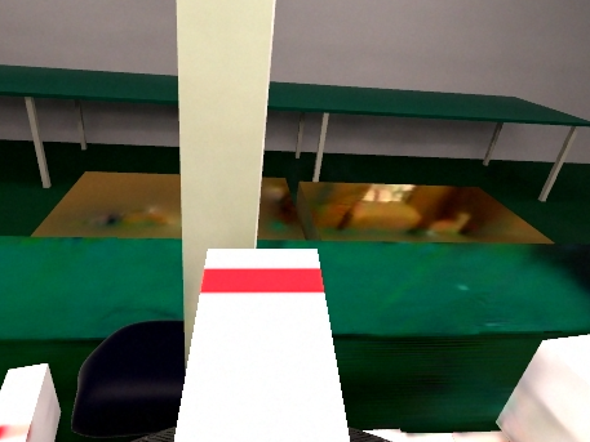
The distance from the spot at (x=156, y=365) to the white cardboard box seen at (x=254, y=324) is twenty-two inches.
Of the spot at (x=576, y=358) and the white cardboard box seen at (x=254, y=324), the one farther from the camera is the spot at (x=576, y=358).
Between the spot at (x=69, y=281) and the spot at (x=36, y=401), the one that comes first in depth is the spot at (x=36, y=401).
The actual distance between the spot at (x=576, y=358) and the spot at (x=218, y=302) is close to fifteen inches.
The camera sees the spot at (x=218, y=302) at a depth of seven inches.
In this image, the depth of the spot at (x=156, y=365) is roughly twenty-five inches.
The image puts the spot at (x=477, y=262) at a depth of forty-eight inches.
